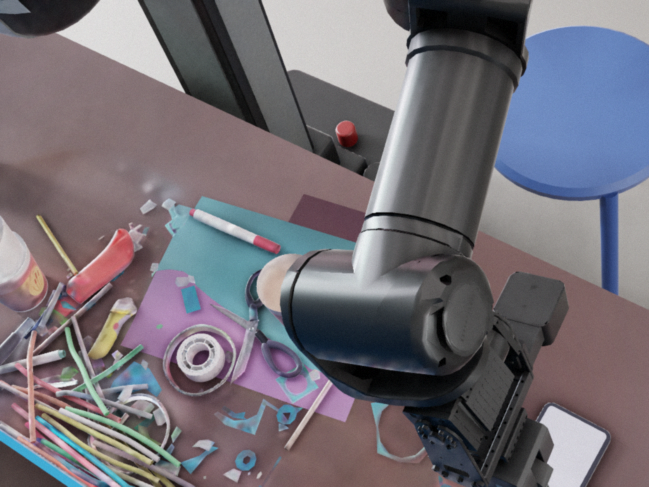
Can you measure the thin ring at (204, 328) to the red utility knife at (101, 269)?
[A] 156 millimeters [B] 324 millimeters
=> A
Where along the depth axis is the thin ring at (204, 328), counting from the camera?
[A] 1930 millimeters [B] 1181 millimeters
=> B
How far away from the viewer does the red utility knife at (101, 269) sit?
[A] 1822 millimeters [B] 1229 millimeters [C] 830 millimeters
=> B
